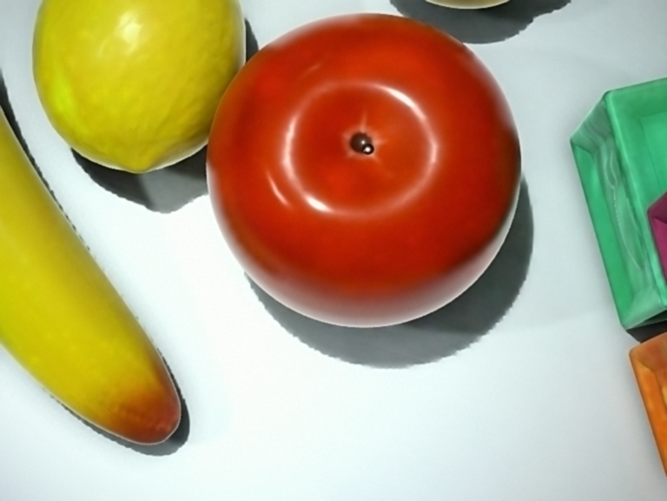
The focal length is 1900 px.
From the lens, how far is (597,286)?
50.0 cm

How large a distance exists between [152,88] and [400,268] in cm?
7.5

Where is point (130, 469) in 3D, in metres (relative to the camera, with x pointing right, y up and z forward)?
(-0.052, -0.056, 0.488)

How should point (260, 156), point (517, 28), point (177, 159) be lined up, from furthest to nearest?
point (517, 28) > point (177, 159) > point (260, 156)

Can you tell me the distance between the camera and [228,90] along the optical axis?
446mm

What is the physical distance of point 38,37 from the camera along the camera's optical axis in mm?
463

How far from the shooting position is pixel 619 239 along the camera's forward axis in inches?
19.33

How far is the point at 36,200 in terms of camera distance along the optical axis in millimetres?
465

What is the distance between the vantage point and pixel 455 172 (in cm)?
42.8

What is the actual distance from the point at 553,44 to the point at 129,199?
0.394 feet

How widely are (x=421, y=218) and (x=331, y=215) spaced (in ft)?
0.07

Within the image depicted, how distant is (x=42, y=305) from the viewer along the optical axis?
459mm

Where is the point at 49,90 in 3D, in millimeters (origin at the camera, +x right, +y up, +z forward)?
(-68, 39, 460)

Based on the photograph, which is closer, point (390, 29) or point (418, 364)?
point (390, 29)

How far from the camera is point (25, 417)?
1.604ft

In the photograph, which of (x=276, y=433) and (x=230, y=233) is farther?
(x=276, y=433)

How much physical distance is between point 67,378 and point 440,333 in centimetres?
9.9
